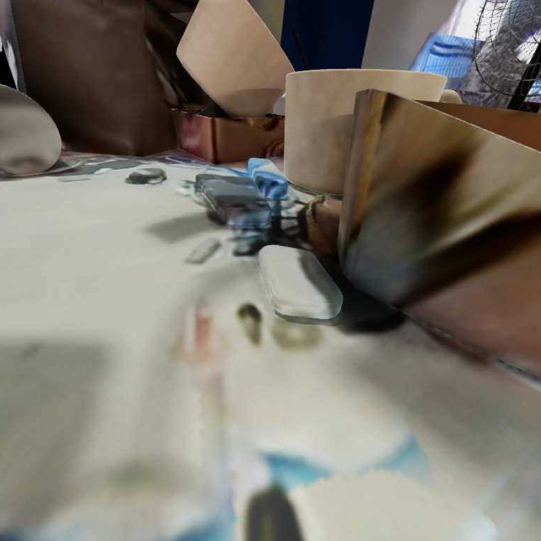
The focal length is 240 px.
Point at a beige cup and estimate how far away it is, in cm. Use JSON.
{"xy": [227, 47], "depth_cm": 20.9}
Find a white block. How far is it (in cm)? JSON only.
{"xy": [308, 280], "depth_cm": 8.0}
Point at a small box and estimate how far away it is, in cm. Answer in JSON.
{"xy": [206, 131], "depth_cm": 24.3}
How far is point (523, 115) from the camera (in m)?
0.118
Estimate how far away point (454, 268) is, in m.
0.064
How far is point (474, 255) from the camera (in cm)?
5.9
